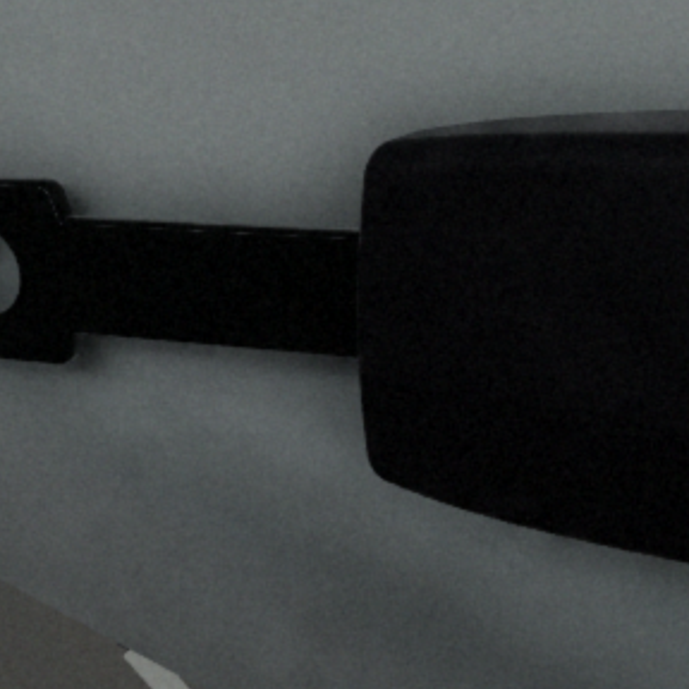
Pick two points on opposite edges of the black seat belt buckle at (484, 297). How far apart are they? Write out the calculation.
Real span ≈ 4.7 cm
Endpoints: (484, 122), (484, 516)
Span in the image = 516 - 122 = 394 px
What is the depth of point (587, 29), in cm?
14.5
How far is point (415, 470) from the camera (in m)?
0.147
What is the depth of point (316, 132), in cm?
16.2
